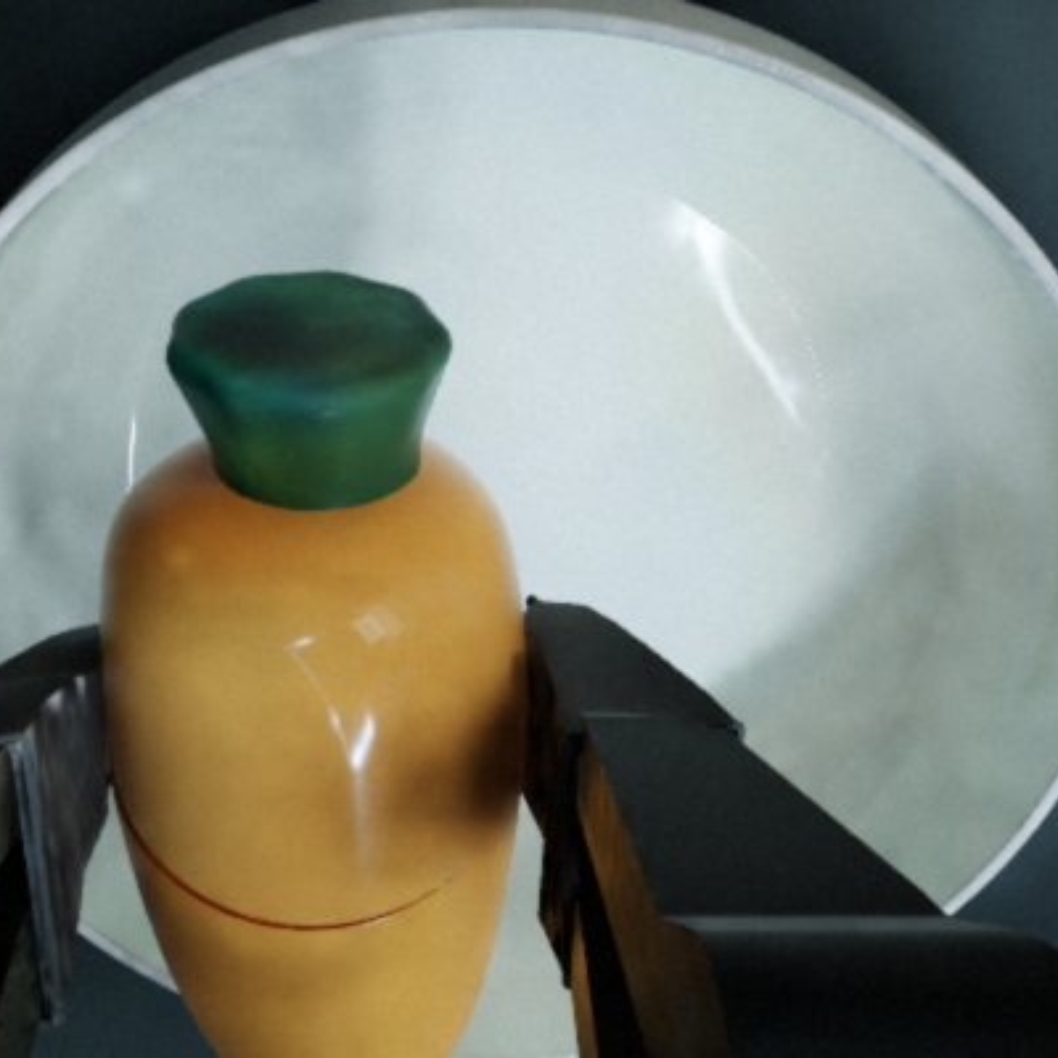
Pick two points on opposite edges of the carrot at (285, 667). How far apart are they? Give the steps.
True span: about 3.3 cm
Endpoints: (103, 676), (525, 657)
Apparent span = sqrt((525 - 103)^2 + (676 - 657)^2) = 422 px
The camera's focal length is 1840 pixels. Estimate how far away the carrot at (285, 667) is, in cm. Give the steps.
Depth = focal length * true span / apparent span = 1840 * 3.3 / 422 = 14.4 cm
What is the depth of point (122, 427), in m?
0.19
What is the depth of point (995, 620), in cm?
19.3
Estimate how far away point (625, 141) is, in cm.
17.9
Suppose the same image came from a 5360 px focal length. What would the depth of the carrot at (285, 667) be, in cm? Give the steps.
Depth = focal length * true span / apparent span = 5360 * 3.3 / 422 = 41.9 cm
